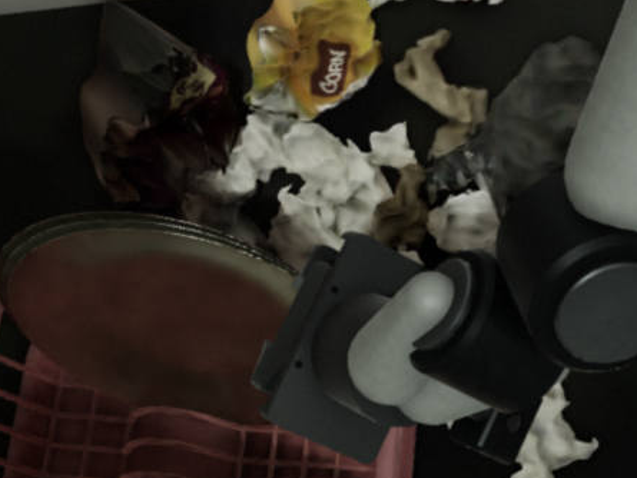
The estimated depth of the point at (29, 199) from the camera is one hundred five centimetres.
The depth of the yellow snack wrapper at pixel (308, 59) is one hundred one centimetres.
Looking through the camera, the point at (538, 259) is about forty-seven centimetres away.
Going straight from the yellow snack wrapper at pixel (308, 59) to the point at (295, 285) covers thirty-six centimetres.
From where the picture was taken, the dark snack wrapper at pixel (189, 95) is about ninety-six centimetres away.
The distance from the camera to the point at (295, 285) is sixty-nine centimetres.
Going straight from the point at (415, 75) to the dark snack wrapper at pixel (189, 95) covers eighteen centimetres.
